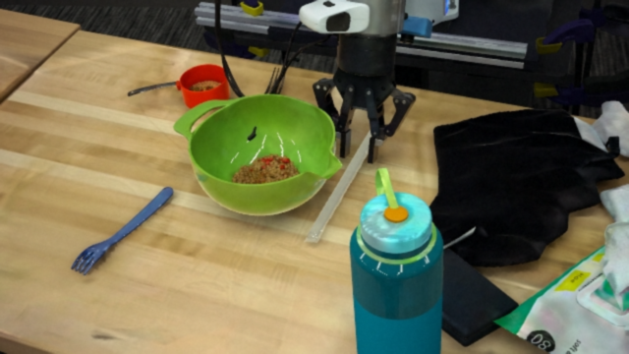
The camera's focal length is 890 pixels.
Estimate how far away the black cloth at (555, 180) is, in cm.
112.2
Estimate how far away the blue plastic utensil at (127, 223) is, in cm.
120.8
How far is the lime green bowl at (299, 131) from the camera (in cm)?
115.6
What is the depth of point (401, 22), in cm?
112.1
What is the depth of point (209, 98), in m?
1.321
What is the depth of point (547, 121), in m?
1.228
